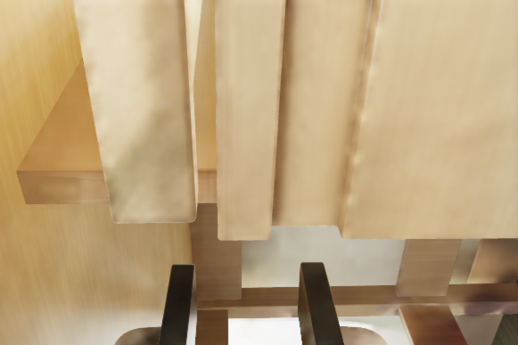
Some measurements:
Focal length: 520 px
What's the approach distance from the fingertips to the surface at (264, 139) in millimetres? 9 mm from the fingertips.
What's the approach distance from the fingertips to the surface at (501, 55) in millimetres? 6 mm from the fingertips.
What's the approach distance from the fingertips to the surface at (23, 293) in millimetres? 17 mm from the fingertips.
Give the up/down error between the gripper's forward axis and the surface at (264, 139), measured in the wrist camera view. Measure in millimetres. 48 mm up relative to the gripper axis.
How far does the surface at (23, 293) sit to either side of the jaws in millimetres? That's 81 mm to the left.
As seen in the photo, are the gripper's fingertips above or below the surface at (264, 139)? The gripper's fingertips appear below the surface at (264, 139) in the photo.
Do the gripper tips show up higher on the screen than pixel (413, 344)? Yes.
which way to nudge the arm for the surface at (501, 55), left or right Easy: right.
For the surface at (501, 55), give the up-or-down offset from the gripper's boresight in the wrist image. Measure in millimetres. You need 73 mm up.
